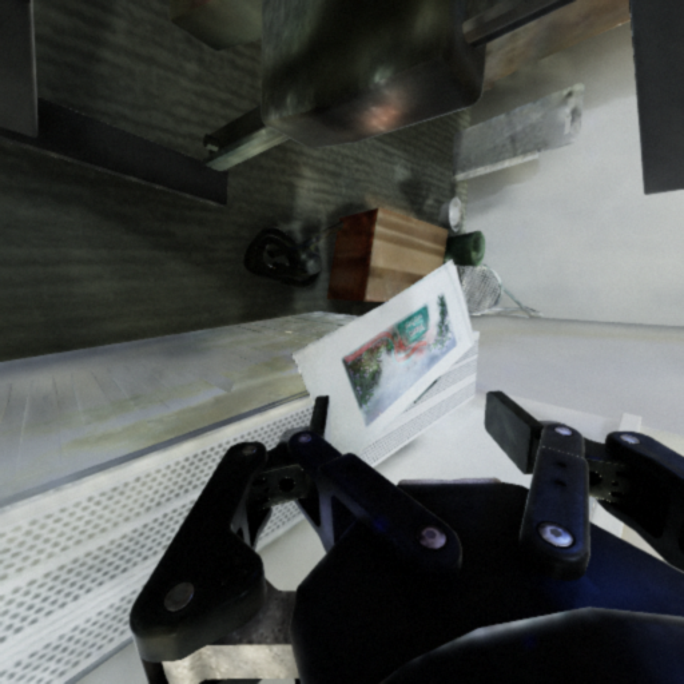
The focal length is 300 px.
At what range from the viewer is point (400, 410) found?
341 mm

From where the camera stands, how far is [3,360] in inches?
19.83

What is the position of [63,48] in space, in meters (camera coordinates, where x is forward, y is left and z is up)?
(0.505, 0.464, 0.488)

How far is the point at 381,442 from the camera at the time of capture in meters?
0.349

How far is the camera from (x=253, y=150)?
0.123 m

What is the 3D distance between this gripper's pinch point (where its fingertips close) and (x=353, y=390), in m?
0.133

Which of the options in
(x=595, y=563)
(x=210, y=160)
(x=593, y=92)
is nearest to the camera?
(x=595, y=563)

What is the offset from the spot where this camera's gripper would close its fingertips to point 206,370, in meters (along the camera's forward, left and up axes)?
(0.184, 0.190, -0.001)

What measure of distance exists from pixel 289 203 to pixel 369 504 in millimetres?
883

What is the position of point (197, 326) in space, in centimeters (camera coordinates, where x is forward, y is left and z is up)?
(70.9, 33.9, 3.6)

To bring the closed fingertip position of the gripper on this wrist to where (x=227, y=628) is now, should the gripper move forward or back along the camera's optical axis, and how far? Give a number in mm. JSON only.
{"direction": "back", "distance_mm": 108}

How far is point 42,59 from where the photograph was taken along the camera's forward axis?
0.490 metres

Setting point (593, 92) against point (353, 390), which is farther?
point (593, 92)

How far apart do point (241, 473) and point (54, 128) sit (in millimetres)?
637

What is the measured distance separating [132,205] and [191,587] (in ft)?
2.400

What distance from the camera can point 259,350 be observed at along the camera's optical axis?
0.431 metres

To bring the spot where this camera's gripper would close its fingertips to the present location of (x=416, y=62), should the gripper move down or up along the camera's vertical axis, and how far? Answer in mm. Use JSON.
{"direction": "up", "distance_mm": 94}

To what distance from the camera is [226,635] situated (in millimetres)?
58

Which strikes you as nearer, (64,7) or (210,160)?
(210,160)

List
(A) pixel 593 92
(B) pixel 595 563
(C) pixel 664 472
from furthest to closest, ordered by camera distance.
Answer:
(A) pixel 593 92 > (C) pixel 664 472 > (B) pixel 595 563

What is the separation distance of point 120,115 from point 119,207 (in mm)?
166

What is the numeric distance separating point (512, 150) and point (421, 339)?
4.283 feet

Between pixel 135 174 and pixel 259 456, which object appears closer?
pixel 259 456

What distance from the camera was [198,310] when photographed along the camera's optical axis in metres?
0.707

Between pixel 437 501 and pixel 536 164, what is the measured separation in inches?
65.69

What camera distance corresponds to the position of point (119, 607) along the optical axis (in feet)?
0.601

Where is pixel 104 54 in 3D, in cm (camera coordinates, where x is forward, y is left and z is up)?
(54.1, 42.3, 51.3)
